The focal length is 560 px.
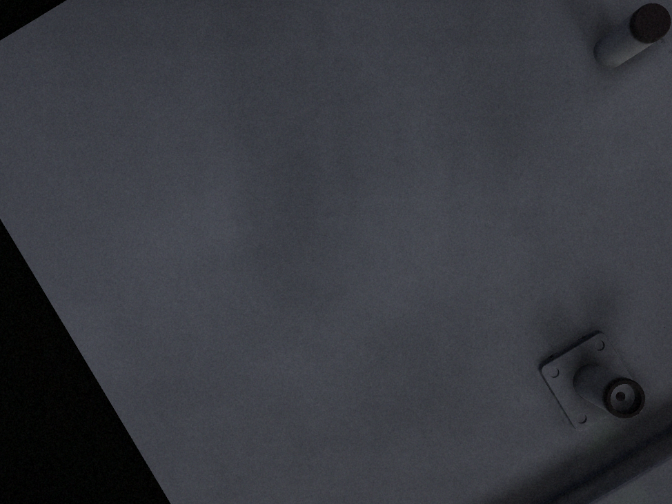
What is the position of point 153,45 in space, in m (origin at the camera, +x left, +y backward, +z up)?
(0.043, -0.131, 0.049)

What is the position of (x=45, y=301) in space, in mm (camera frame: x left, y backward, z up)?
(73, -138, -12)

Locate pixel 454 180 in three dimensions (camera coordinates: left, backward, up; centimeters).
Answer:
(-2.8, -13.1, 1.7)

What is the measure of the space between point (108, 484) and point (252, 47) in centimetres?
11.3

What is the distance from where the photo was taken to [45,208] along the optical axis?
0.132 meters

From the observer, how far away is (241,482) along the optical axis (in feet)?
0.434

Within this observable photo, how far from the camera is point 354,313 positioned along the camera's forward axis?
13.2 cm

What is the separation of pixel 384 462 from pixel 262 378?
0.035 m

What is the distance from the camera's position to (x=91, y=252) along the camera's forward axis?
132 millimetres

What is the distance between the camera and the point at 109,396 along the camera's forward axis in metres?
0.132

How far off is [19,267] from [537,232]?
0.127m

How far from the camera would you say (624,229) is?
131 millimetres

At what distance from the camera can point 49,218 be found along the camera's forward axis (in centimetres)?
13.2

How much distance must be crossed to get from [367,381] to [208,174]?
62mm

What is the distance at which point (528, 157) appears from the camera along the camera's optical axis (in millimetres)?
131

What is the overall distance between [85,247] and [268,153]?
4.9cm

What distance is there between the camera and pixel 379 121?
0.430 ft

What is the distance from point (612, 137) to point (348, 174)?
0.062 meters
